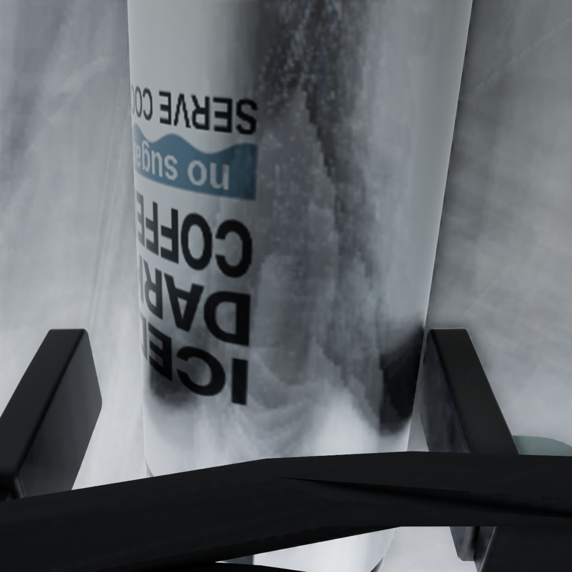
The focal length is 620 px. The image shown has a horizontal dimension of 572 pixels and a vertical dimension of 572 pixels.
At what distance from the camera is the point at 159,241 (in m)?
0.10

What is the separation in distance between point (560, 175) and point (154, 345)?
0.09 m

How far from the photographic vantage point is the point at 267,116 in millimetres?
84

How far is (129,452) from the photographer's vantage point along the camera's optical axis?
0.20 metres

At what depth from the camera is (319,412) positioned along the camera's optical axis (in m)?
0.10

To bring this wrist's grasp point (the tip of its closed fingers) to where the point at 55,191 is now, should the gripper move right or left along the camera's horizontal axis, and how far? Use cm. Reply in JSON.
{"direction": "left", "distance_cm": 4.4}

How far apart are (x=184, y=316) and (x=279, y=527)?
6.4 cm

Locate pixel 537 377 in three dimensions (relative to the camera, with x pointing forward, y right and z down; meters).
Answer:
(0.137, 0.056, 0.020)

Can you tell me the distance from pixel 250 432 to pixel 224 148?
47 millimetres

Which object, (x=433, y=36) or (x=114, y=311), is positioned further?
(x=114, y=311)

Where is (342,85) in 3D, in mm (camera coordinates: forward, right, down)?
(83, 8, -27)

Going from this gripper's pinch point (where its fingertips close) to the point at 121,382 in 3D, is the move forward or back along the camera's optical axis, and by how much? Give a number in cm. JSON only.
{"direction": "forward", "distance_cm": 5.3}

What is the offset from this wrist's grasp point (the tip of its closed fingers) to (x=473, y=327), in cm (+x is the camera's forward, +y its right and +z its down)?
(0.8, 4.8, -0.3)

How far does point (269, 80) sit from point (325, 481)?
0.190 ft

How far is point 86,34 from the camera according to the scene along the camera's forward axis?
12.0cm

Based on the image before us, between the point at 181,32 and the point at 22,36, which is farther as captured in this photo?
the point at 22,36

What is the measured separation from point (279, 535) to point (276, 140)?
0.06 meters

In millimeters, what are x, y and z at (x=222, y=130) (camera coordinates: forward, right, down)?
(86, -9, -22)

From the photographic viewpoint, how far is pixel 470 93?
0.410 feet

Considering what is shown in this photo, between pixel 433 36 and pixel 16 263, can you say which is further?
pixel 16 263

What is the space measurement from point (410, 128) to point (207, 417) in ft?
0.19

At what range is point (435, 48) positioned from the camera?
88 mm

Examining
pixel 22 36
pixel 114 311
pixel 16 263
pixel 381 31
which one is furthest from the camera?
pixel 114 311

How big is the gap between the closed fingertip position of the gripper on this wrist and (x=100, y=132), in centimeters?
5.9

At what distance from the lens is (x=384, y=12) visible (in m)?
0.08

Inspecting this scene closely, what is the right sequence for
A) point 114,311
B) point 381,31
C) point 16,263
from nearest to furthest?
point 381,31 → point 16,263 → point 114,311

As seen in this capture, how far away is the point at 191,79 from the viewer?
0.09 m
